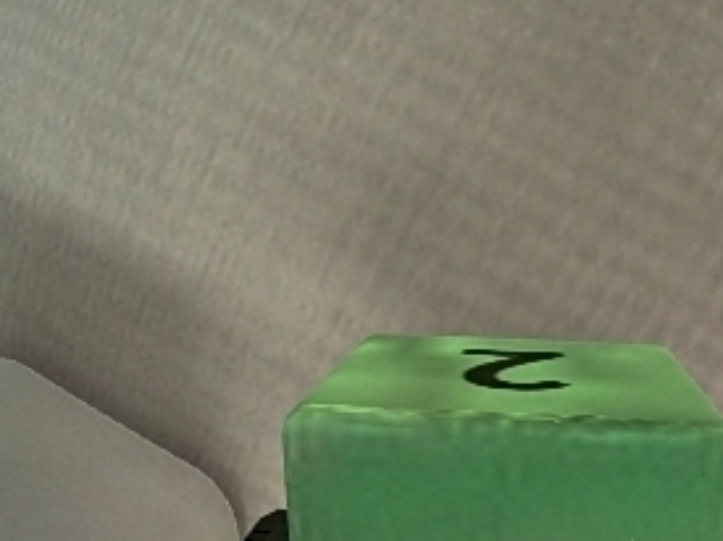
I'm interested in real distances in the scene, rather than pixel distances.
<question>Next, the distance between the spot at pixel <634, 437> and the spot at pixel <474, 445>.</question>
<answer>2.4 cm.</answer>
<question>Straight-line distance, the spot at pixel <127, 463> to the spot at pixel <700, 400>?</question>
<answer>19.0 cm.</answer>
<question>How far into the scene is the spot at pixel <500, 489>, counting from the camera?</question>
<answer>11.0 cm.</answer>
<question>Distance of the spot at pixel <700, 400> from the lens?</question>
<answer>11.7 cm.</answer>
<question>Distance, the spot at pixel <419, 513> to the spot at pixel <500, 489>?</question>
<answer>1.3 cm.</answer>
